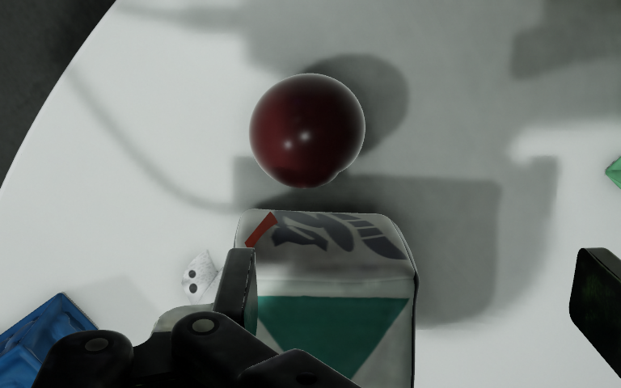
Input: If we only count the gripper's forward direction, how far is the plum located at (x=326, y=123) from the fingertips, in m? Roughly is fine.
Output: Around 0.09m to go.
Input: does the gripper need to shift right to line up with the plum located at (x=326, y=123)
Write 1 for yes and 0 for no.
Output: 0
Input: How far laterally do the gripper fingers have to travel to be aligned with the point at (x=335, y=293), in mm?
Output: Estimate: 16mm left.
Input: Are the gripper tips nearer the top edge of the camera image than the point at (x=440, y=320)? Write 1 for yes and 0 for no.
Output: 1.
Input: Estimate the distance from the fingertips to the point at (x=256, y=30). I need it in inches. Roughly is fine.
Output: I'd put it at 6in.
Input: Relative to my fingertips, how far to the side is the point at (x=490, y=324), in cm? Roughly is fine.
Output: 8cm right to line up with the point at (x=490, y=324).
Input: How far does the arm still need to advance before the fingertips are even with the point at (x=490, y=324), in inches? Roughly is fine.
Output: Approx. 6in.
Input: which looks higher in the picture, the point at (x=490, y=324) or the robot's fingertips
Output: The robot's fingertips are higher in the picture.
